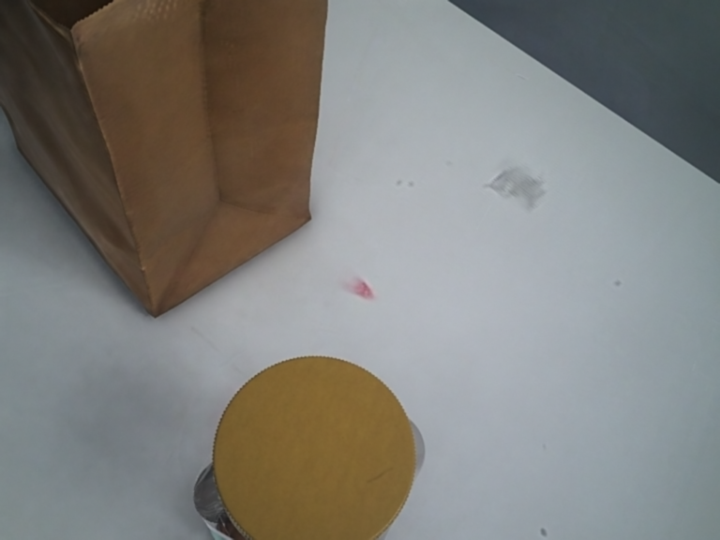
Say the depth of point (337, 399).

34 cm

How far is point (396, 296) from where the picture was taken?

54 cm

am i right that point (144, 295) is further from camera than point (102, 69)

yes

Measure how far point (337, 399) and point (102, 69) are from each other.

18 cm

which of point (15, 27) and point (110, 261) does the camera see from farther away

point (110, 261)

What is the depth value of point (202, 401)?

49 cm

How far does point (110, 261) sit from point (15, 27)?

19 cm

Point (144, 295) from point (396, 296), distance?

18 cm

